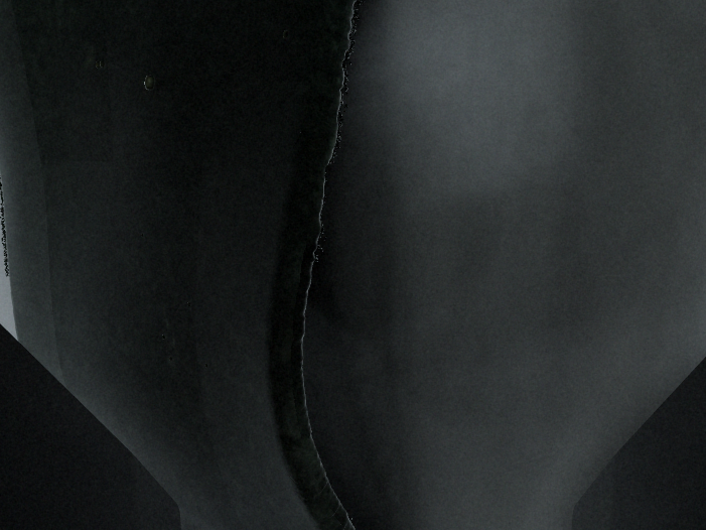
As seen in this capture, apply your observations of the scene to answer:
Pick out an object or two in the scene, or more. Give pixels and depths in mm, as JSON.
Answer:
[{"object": "dark green cloth", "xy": [150, 255], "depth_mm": 133}]

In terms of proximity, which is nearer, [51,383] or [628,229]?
[51,383]

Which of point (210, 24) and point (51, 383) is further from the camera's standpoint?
point (210, 24)

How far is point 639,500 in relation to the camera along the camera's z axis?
2.46 inches

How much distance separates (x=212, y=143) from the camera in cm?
12.0

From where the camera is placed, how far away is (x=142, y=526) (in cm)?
7.3

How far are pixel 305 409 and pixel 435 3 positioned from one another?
0.196ft

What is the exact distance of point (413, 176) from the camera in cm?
11.2

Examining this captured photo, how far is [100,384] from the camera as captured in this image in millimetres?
155

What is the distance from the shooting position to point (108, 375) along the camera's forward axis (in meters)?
0.150

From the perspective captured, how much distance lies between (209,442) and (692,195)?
8.7 cm

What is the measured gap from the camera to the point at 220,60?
0.118m

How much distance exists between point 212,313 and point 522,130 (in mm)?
56

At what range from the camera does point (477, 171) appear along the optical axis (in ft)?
0.342

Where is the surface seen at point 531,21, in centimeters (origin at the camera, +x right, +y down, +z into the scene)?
(2.3, -3.1, 9.4)

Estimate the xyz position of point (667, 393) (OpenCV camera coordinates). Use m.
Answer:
(0.041, 0.017, 0.093)

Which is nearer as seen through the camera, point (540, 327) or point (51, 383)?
point (51, 383)

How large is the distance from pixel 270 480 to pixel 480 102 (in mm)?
66
